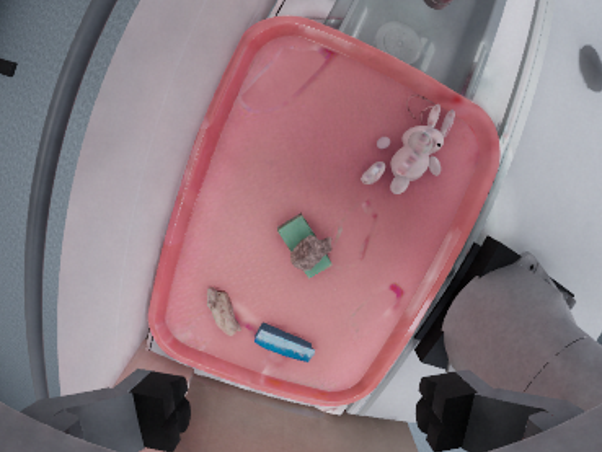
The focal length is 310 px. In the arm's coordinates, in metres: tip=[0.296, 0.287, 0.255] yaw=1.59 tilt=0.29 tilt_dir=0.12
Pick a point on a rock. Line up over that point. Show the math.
Rock: pixel (317, 248)
Spot straight below the gripper: (294, 212)
Gap right in the picture ~ 0.020 m
Gap up in the picture ~ -0.027 m
Picture right, in the arm's axes = (cos(yaw), sin(yaw)) = (cos(1.59), sin(1.59)) = (-0.019, 1.000)
Picture up, in the arm's axes = (-sin(yaw), cos(yaw)) = (-1.000, -0.019)
Move = gap right * picture right + gap up * picture up = 0.020 * (-0.019, 1.000) + (-0.027) * (-1.000, -0.019) = (0.027, 0.021) m
Goal = tip + move = (0.296, 0.287) + (0.027, 0.021) = (0.323, 0.308) m
Length of the move = sqrt(0.027**2 + 0.021**2) = 0.034 m
Lined up before the move (within 0.02 m)? 0.034 >= 0.02, so no
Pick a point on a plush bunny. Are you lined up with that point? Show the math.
Plush bunny: pixel (415, 167)
Spot straight below the gripper: (294, 212)
Gap right in the picture ~ 0.112 m
Gap up in the picture ~ 0.051 m
Picture right, in the arm's axes = (cos(yaw), sin(yaw)) = (cos(1.59), sin(1.59)) = (-0.019, 1.000)
Picture up, in the arm's axes = (-sin(yaw), cos(yaw)) = (-1.000, -0.019)
Move = gap right * picture right + gap up * picture up = 0.112 * (-0.019, 1.000) + 0.051 * (-1.000, -0.019) = (-0.053, 0.111) m
Goal = tip + move = (0.296, 0.287) + (-0.053, 0.111) = (0.243, 0.398) m
Length of the move = sqrt((-0.053)**2 + 0.111**2) = 0.123 m
Lined up (within 0.02 m)? 0.123 >= 0.02, so no
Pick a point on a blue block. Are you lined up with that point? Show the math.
Blue block: pixel (278, 338)
Spot straight below the gripper: (294, 212)
Gap right in the picture ~ -0.020 m
Gap up in the picture ~ -0.140 m
Picture right, in the arm's axes = (cos(yaw), sin(yaw)) = (cos(1.59), sin(1.59)) = (-0.019, 1.000)
Picture up, in the arm's axes = (-sin(yaw), cos(yaw)) = (-1.000, -0.019)
Move = gap right * picture right + gap up * picture up = -0.020 * (-0.019, 1.000) + (-0.140) * (-1.000, -0.019) = (0.140, -0.017) m
Goal = tip + move = (0.296, 0.287) + (0.140, -0.017) = (0.436, 0.270) m
Length of the move = sqrt(0.140**2 + (-0.017)**2) = 0.141 m
Lined up (within 0.02 m)? 0.141 >= 0.02, so no
